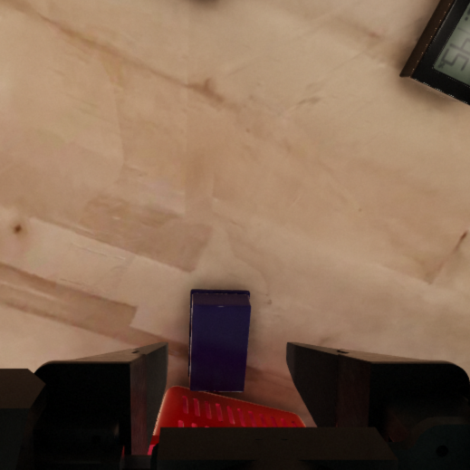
Query: What width must the gripper clear to close on the dark purple box seen at (220,331)? (Unit: cm) Number only.
Result: 3.1
Query: Work out how far the dark purple box seen at (220,331) is from the camera's viewpoint. (Unit: cm) Number only.
Result: 20.9
Query: How long is it, the dark purple box seen at (220,331)? (Unit: cm) Number only.
Result: 5.8
